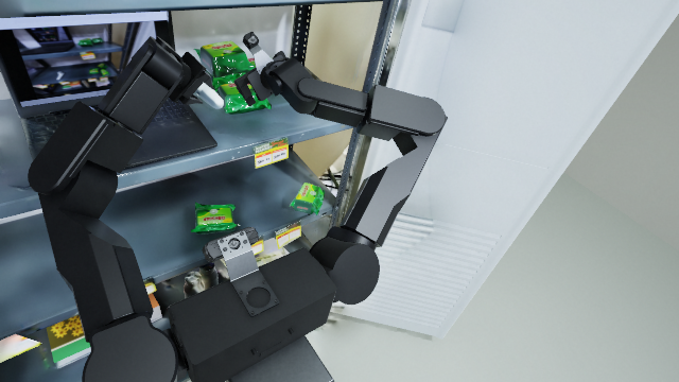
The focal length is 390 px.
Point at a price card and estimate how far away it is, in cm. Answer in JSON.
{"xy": [277, 153], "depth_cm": 107.3}
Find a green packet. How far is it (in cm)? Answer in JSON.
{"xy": [215, 61], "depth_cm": 107.5}
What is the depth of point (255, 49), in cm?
87.6
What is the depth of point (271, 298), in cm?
65.7
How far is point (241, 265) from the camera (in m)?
0.677
